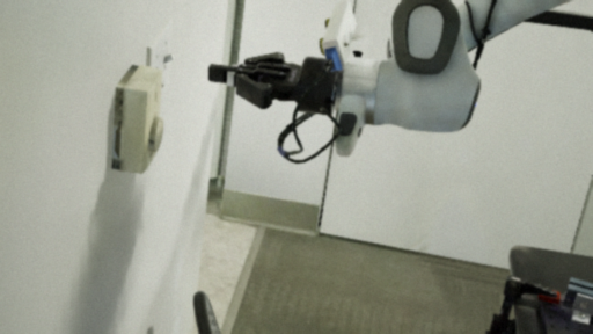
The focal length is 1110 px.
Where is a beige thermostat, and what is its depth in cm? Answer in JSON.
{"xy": [134, 136], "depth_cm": 134.7}
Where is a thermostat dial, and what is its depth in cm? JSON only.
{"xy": [154, 128], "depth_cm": 136.0}
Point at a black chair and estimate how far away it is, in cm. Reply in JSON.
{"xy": [207, 322], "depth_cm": 176.6}
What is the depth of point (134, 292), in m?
1.67
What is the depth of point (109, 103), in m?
1.31
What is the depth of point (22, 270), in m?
1.09
